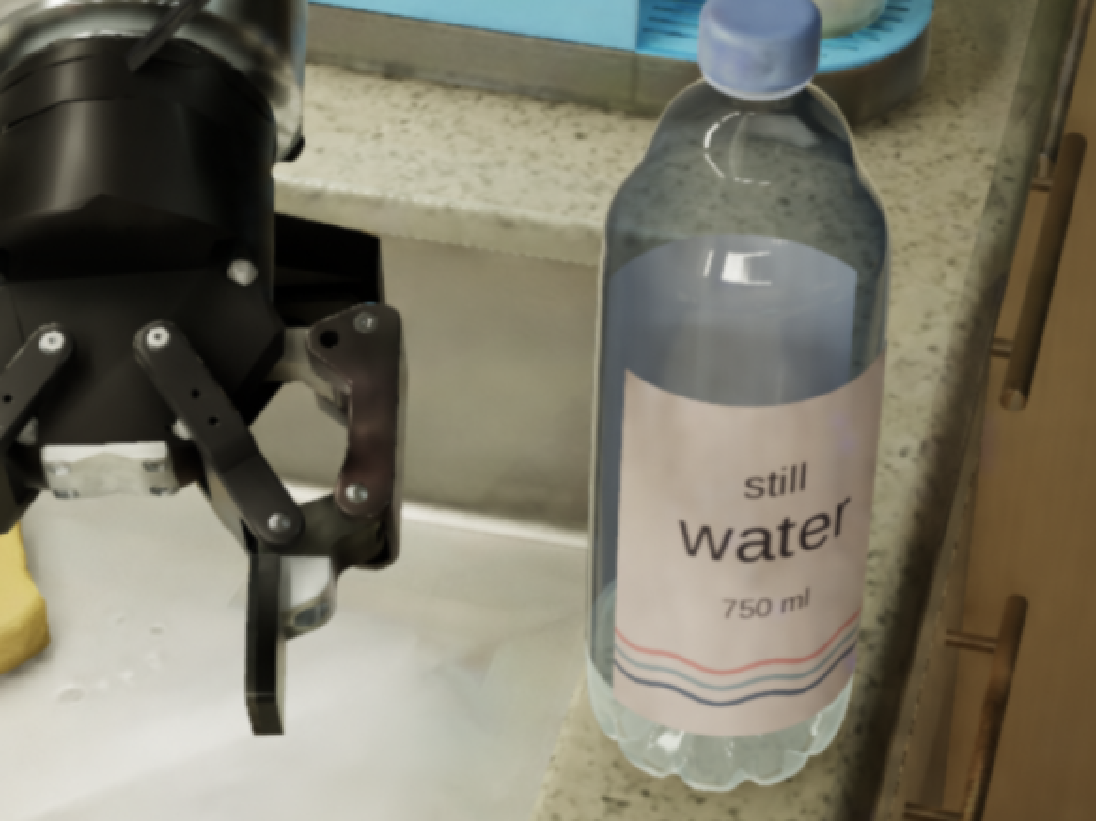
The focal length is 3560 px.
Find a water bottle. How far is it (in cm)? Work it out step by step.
Location: (756, 211)
Endpoints: (592, 424), (879, 439)
Size in pixels = √((879 - 592)² + (439 - 424)²) = 287 px
Real size ≈ 8.0 cm
Depth = focal length × real size / size in pixels = 3560 × 8.0 / 287 = 99.2 cm
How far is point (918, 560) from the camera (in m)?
1.148
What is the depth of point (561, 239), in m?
1.299
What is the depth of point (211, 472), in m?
0.837
